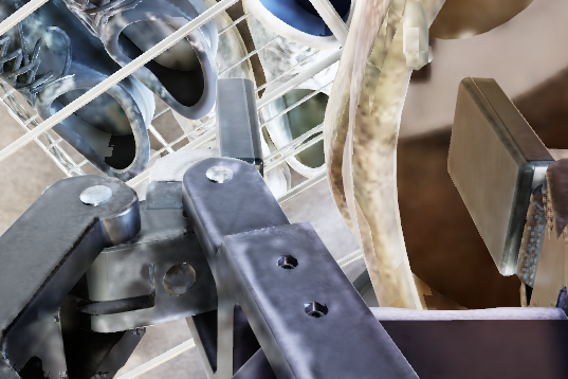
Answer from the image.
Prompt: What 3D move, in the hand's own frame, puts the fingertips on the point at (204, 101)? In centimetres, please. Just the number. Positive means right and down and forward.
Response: (-3.3, 17.4, 40.2)

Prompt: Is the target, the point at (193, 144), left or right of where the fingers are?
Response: left

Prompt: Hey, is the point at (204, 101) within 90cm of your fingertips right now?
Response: yes

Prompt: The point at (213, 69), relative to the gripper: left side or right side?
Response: left

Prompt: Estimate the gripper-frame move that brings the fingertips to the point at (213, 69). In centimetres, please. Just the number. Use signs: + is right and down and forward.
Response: (-2.6, 15.2, 41.1)

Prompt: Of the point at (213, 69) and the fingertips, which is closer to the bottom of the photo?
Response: the fingertips

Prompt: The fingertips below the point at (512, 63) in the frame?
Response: yes

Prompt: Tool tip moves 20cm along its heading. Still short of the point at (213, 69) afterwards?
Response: yes

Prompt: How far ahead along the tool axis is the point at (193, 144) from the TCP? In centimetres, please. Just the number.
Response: 6.1

